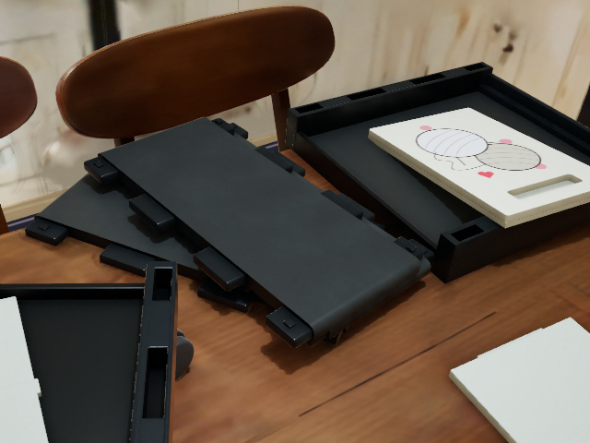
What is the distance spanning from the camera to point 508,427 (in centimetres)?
62.4

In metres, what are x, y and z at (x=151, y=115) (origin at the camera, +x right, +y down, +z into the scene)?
(-0.196, -0.144, 0.971)

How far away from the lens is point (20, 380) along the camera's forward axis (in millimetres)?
520

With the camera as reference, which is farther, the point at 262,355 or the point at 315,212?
the point at 315,212

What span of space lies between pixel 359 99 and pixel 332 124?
0.180ft

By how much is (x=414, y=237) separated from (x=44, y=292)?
1.334 feet

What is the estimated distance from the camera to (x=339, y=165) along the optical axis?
2.949 feet

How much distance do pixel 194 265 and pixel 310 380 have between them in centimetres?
18.0

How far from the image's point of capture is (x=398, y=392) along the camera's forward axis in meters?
0.659

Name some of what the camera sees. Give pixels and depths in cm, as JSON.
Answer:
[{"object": "black side panel", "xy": [194, 172], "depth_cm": 83.1}, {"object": "cream panel", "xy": [524, 173], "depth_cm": 85.3}, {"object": "chair", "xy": [241, 69], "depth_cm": 106.0}]

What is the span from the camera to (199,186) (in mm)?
808

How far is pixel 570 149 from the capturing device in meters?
1.005

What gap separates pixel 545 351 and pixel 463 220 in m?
0.200

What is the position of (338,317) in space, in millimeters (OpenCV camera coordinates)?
(41, 90, 668)

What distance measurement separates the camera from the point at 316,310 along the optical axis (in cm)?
66.5

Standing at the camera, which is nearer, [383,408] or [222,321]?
[383,408]

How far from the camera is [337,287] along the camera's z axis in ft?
2.273

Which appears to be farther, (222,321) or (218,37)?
(218,37)
